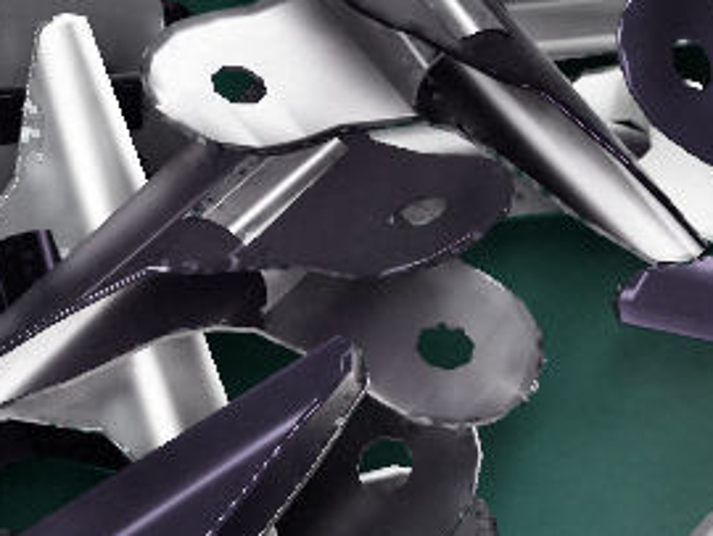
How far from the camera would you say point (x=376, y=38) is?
39.7 centimetres, roughly.
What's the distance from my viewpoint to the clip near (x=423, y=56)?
39.3 centimetres.
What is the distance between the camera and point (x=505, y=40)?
About 39.7 centimetres.
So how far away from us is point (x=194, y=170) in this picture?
Estimated at 39.7 centimetres.
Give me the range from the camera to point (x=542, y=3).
Depth: 43.0 centimetres.
